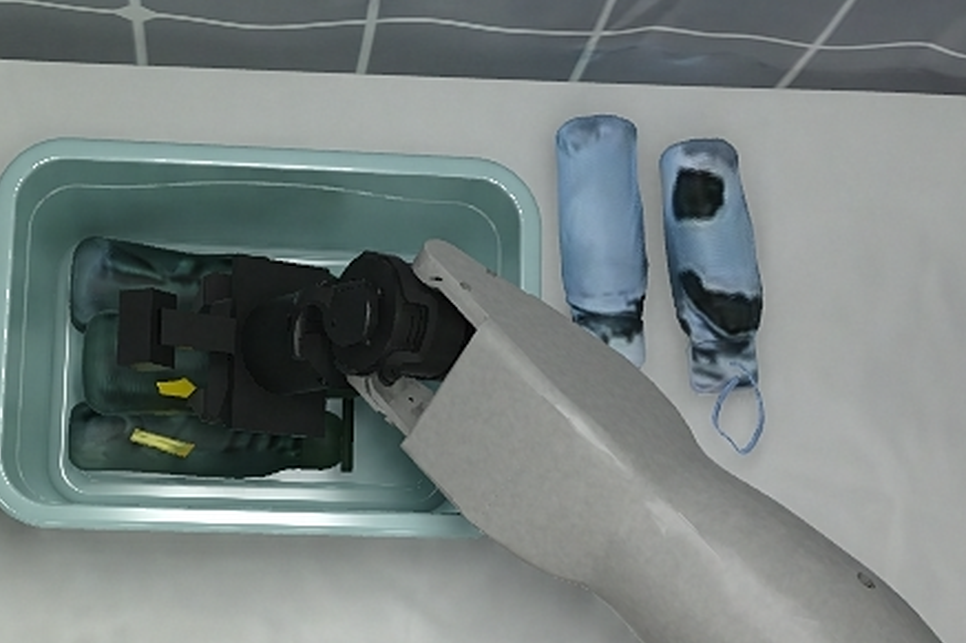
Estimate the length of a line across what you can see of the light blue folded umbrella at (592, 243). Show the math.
Real span ≈ 5.7 cm
Edge pixels: (559, 246), (645, 239)
Span in pixels = √((645 - 559)² + (246 - 239)²) = 86 px
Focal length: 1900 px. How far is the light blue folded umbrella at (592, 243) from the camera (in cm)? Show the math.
Depth = focal length × real span / span in pixels = 1900 × 5.7 / 86 = 125.9 cm
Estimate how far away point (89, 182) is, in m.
1.132
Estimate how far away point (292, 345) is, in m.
1.035
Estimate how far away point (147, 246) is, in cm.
122.7
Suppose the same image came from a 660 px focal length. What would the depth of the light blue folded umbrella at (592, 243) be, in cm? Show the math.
Depth = focal length × real span / span in pixels = 660 × 5.7 / 86 = 43.7 cm
